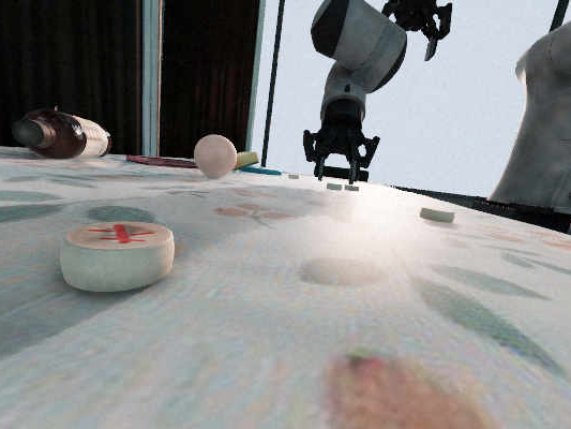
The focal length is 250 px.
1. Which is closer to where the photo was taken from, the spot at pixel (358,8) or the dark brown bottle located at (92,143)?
dark brown bottle located at (92,143)
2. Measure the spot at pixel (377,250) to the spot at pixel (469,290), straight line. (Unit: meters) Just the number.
0.036
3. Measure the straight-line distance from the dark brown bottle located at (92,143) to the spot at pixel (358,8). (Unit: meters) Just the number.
0.477
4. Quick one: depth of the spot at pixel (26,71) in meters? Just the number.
0.472
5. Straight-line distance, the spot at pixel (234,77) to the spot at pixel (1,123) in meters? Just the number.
0.816
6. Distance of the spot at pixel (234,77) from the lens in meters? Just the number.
1.071
